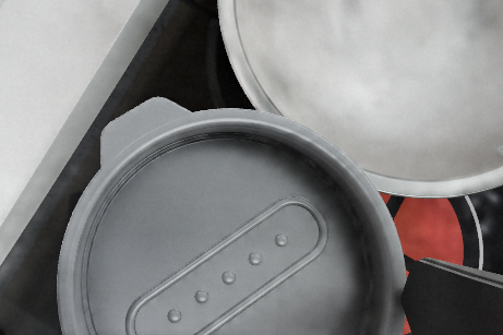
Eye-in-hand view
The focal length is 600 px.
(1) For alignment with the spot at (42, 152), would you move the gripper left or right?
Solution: left
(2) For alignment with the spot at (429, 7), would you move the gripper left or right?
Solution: right
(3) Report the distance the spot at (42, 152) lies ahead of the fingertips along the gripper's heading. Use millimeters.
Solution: 65
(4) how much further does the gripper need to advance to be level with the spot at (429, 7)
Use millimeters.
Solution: 90
